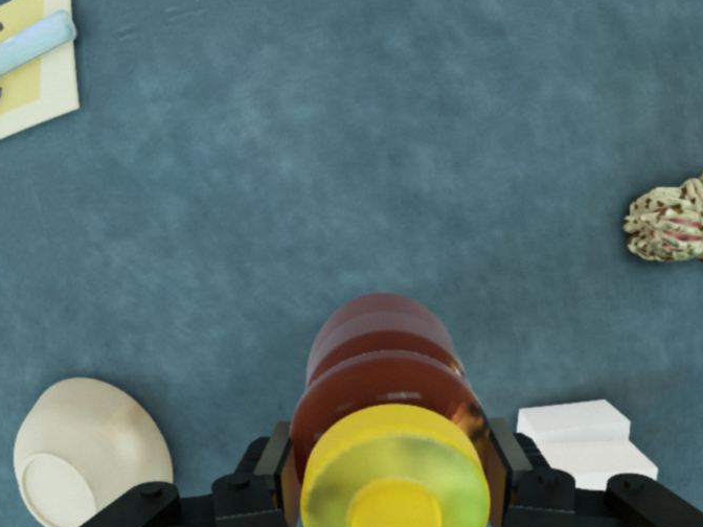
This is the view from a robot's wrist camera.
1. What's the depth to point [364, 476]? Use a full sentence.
Measured from the camera, point [364, 476] is 0.107 meters away.
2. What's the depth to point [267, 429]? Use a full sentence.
Measured from the camera, point [267, 429] is 0.309 meters away.
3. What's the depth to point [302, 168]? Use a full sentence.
Measured from the camera, point [302, 168] is 0.295 meters away.
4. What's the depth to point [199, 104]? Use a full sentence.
Measured from the camera, point [199, 104] is 0.294 meters away.
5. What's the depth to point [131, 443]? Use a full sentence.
Measured from the camera, point [131, 443] is 0.287 meters away.
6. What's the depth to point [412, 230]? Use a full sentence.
Measured from the camera, point [412, 230] is 0.295 meters away.
